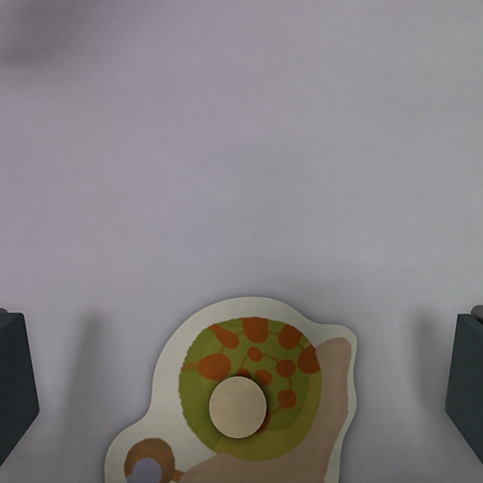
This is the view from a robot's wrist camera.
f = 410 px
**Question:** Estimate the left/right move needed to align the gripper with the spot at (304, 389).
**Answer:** right: 1.5 cm

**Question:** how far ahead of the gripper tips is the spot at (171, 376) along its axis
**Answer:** 1.9 cm

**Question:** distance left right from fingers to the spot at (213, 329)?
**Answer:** left: 0.7 cm

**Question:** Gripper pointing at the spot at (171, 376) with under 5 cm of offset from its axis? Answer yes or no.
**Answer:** yes

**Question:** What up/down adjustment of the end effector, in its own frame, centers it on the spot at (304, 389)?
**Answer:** down: 1.7 cm

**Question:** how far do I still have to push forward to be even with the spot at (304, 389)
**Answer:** 1.7 cm

